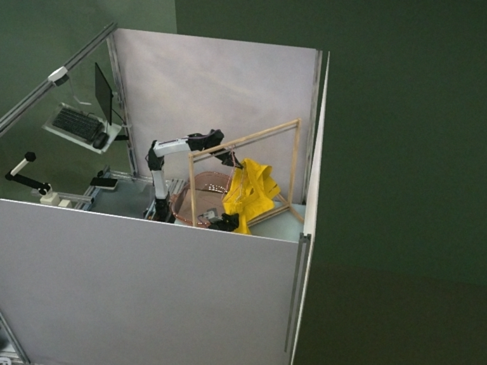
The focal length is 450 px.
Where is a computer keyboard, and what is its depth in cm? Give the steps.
Position in the image: (85, 125)
Edge pixels: (73, 134), (81, 114)
Size in the image = √((81 − 73)² + (134 − 114)²) = 22 px
True size ≈ 12.9 cm
Depth = focal length × true size ÷ size in the image = 450 × 12.9 ÷ 22 = 263.9 cm
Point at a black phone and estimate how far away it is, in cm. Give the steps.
Position in the image: (96, 182)
Edge pixels: (91, 181), (115, 183)
Size in the image = √((115 − 91)² + (183 − 181)²) = 24 px
True size ≈ 14.8 cm
Depth = focal length × true size ÷ size in the image = 450 × 14.8 ÷ 24 = 277.5 cm
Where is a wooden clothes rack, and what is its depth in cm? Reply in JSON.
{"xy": [288, 206], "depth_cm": 255.9}
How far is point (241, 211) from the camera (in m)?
2.147
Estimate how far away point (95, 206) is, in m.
2.579
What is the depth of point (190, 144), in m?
2.159
